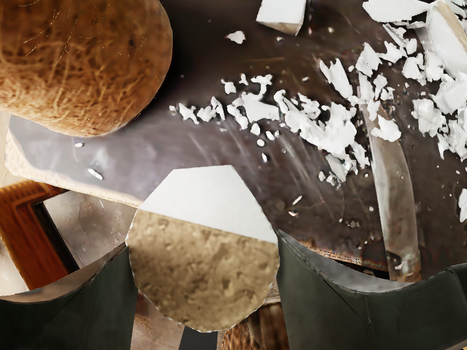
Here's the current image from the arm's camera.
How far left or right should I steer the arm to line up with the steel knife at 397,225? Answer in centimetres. 14.4 cm to the right
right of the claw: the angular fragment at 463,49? Yes
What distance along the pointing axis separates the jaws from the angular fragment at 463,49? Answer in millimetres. 86 mm
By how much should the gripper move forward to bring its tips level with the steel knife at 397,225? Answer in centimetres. 2.7 cm
